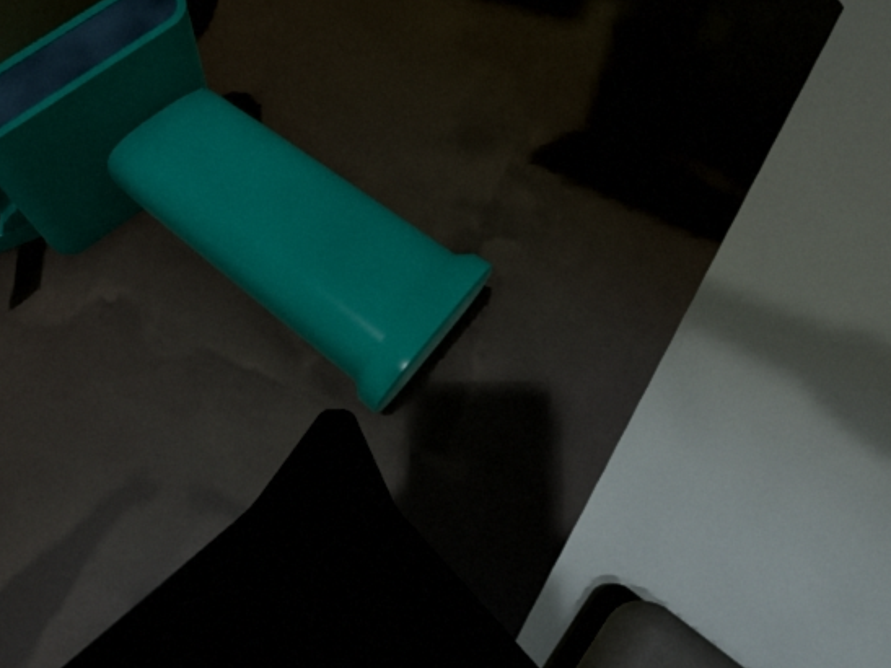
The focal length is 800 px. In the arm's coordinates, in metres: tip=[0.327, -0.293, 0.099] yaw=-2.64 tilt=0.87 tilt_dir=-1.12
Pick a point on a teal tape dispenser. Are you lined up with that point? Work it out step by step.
Teal tape dispenser: pixel (51, 111)
Going straight down, the gripper lands at: (330, 506)
Gap right in the picture ≈ -0.071 m
Gap up in the picture ≈ 0.090 m
Picture right, in the arm's axes = (cos(yaw), sin(yaw)) = (cos(-2.64), sin(-2.64)) = (-0.877, -0.481)
Picture up, in the arm's axes = (-sin(yaw), cos(yaw)) = (0.481, -0.877)
Move = gap right * picture right + gap up * picture up = -0.071 * (-0.877, -0.481) + 0.090 * (0.481, -0.877) = (0.106, -0.045) m
Target = tip + move = (0.327, -0.293) + (0.106, -0.045) = (0.433, -0.338) m
Length of the move = sqrt(0.106^2 + (-0.045)^2) = 0.115 m
Lined up (within 0.02 m)? 0.115 >= 0.02, so no
